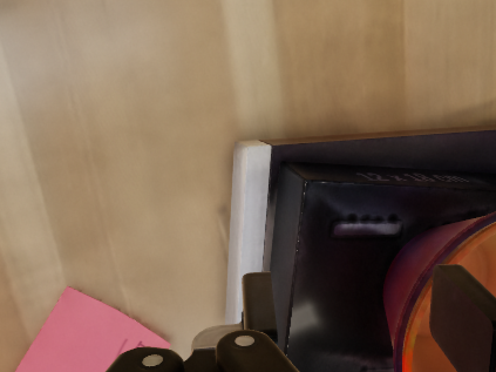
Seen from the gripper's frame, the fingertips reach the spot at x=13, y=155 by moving 5.4 inches to the left, 0.6 inches up and 5.0 inches forward.
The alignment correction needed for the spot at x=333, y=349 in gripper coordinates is 0.9 inches to the right and 3.7 inches down.
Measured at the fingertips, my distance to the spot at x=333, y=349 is 6.5 inches.
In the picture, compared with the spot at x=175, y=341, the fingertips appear higher.
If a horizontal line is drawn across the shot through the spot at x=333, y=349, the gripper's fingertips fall above it.
